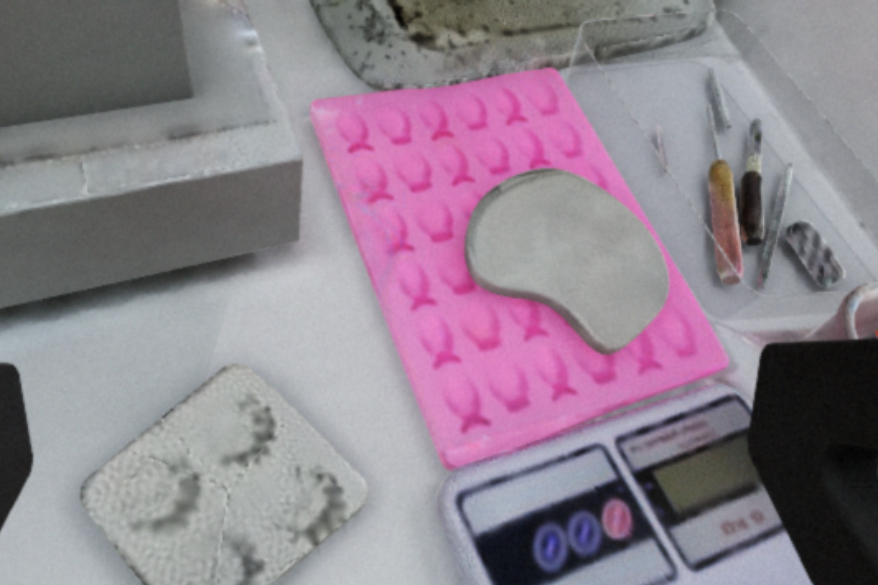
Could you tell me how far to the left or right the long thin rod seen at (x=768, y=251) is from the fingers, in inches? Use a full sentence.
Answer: Centering the tool tip on the long thin rod seen at (x=768, y=251) calls for a sideways translation of 7.2 inches right.
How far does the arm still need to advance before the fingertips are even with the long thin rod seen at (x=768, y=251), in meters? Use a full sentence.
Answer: Along the gripper's pointing direction, the long thin rod seen at (x=768, y=251) lies ahead of the fingertips by 0.264 meters.
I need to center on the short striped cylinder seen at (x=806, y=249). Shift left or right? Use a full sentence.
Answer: To grasp the short striped cylinder seen at (x=806, y=249), the jaws have to slide right.
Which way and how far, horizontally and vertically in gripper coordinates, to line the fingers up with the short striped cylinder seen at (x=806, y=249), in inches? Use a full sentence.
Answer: The alignment correction needed for the short striped cylinder seen at (x=806, y=249) in the gripper's own frame is 7.9 inches right and 1.5 inches down.
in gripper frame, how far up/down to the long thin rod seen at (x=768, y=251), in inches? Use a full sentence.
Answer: The gripper's vertical error to the long thin rod seen at (x=768, y=251), expressed in its own frame, is 1.5 inches down.
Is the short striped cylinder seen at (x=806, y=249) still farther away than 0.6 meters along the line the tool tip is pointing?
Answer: no
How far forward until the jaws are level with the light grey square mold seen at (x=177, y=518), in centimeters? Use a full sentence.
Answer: Along where the gripper points, the separation between its tips and the light grey square mold seen at (x=177, y=518) is 13.8 centimeters.
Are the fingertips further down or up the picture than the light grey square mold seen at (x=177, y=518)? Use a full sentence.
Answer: The fingertips are further up in the picture.
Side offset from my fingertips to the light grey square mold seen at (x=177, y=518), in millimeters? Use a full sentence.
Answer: Centering the tool tip on the light grey square mold seen at (x=177, y=518) calls for a sideways translation of 79 millimeters left.
